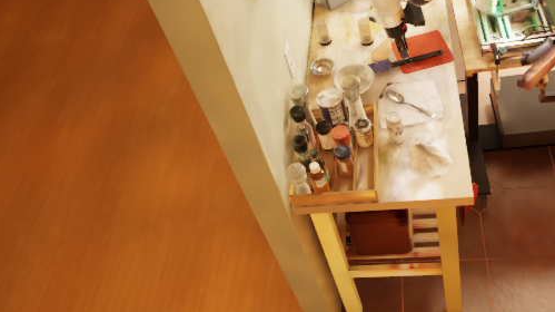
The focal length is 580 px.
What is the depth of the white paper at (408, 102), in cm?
190.6
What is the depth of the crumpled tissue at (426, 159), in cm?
170.0
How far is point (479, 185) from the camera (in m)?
2.630
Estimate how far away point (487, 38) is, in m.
2.104
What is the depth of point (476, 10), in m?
2.219
